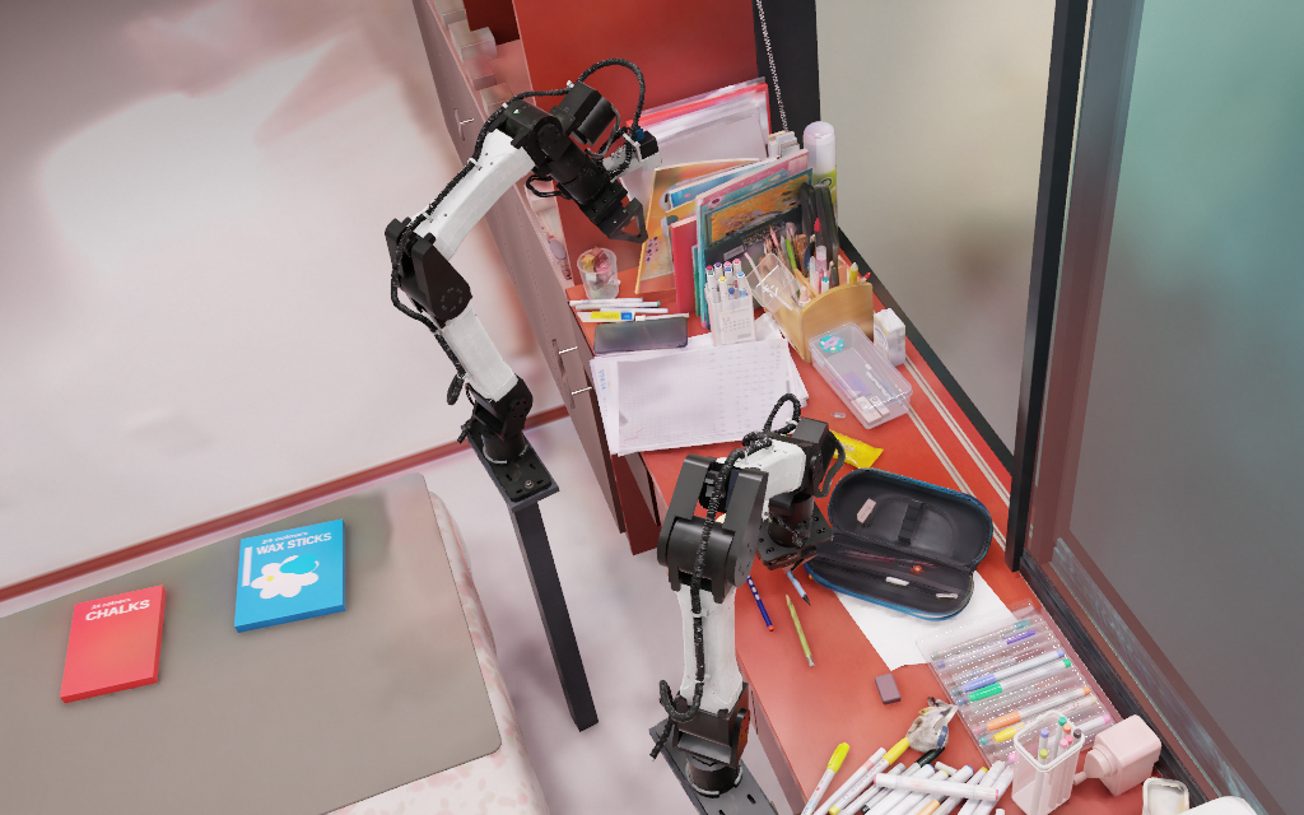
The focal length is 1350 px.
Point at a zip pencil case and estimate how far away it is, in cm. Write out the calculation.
Pixel: (879, 525)
Opposite edges: (829, 519), (976, 566)
Size in pixels = sqrt((976 - 829)^2 + (566 - 519)^2) = 154 px
Physical size ≈ 21.4 cm
Depth = focal length * physical size / size in pixels = 1350 * 21.4 / 154 = 187.6 cm
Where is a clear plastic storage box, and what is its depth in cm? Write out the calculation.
Pixel: (862, 385)
Opposite edges: (836, 394), (883, 355)
Size in pixels = sqrt((883 - 836)^2 + (394 - 355)^2) = 61 px
Physical size ≈ 9.4 cm
Depth = focal length * physical size / size in pixels = 1350 * 9.4 / 61 = 208.0 cm
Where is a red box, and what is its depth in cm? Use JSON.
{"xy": [127, 646], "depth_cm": 232.6}
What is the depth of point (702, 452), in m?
2.073
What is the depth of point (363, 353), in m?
3.529
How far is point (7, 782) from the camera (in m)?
2.183
